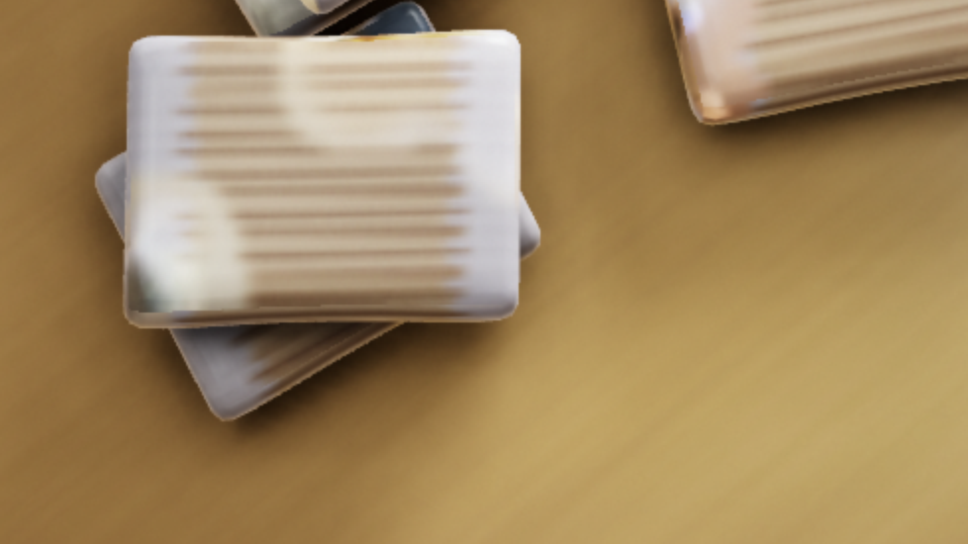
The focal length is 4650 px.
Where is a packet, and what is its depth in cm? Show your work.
Pixel: (284, 198)
Edge pixels: (126, 182), (520, 175)
Apparent size = √((520 − 126)² + (182 − 175)²) = 394 px
Physical size ≈ 7.2 cm
Depth = focal length × physical size ÷ apparent size = 4650 × 7.2 ÷ 394 = 85.0 cm
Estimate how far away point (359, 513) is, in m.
0.874
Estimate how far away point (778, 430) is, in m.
0.881
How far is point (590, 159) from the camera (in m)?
0.887
